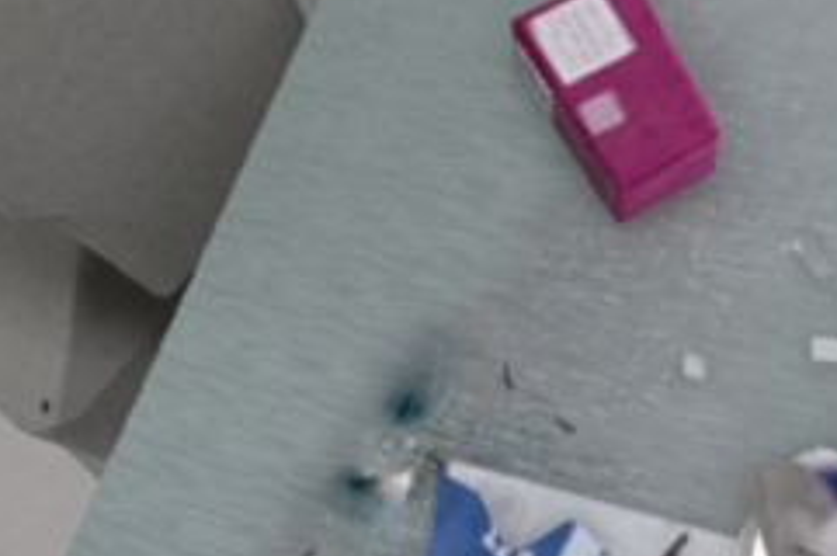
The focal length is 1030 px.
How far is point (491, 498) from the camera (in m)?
0.400
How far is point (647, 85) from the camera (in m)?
0.424
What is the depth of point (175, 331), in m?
0.454
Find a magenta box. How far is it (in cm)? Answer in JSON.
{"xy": [616, 43], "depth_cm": 43.5}
